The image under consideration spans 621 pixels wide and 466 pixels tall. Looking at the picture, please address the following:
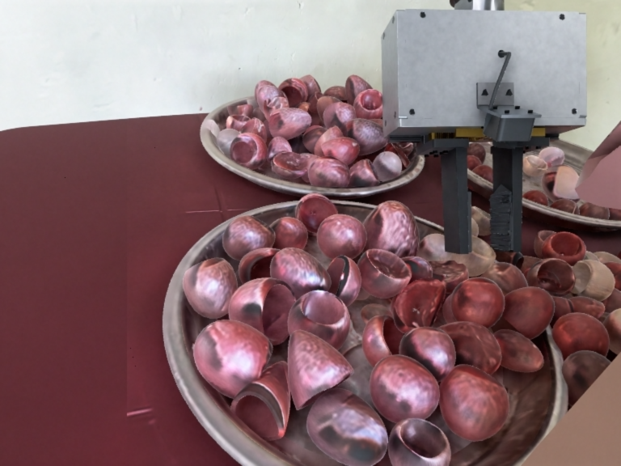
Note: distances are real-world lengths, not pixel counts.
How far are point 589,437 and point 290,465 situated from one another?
5.24 inches

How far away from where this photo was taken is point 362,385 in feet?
0.858

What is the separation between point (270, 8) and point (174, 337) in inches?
38.34

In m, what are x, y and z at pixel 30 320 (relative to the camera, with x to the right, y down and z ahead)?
(-0.179, 0.056, 0.270)

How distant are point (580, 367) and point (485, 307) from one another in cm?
6.1

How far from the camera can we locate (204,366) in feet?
0.733

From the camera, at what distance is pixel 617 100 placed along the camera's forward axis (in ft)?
5.214

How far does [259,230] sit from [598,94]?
5.969 ft

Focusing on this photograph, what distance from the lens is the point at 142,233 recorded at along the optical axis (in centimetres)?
35.5

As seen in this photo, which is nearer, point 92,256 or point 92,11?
point 92,256

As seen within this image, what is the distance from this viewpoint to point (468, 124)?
0.303m

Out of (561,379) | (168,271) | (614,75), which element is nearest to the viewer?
(561,379)

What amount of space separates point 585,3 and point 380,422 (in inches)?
75.43

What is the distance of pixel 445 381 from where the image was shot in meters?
0.241

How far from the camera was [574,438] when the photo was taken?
110 mm

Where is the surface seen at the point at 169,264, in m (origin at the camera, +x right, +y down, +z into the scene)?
(-0.110, 0.025, 0.329)

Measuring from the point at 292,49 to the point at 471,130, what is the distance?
3.040ft

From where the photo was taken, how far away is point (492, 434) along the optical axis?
0.744 feet

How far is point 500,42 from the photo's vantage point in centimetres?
30.3

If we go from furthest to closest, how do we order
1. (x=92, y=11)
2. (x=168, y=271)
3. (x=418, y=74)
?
(x=92, y=11) → (x=168, y=271) → (x=418, y=74)

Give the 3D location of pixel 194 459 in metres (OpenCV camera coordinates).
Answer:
(-0.059, 0.116, 0.215)

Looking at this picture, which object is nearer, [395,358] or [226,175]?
[395,358]
